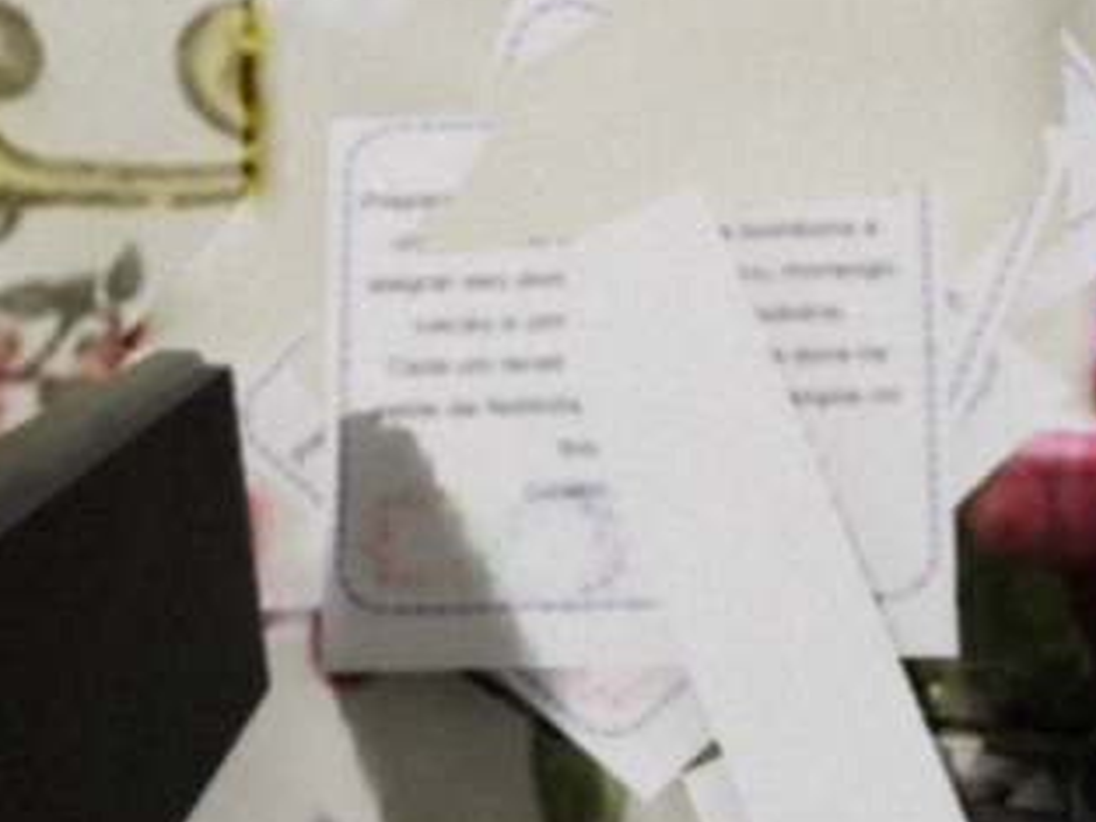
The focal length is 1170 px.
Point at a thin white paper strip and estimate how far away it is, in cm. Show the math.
Position in the image: (873, 795)
Endpoints: (728, 767), (910, 692)
Apparent size = √((910 - 728)² + (767 - 692)²) = 197 px
Real size ≈ 1.9 cm
Depth = focal length × real size / apparent size = 1170 × 1.9 / 197 = 11.3 cm
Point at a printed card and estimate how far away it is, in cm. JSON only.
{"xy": [456, 362], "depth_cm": 11.6}
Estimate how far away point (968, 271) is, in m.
0.117
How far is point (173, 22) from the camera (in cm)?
12.3
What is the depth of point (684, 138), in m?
0.115
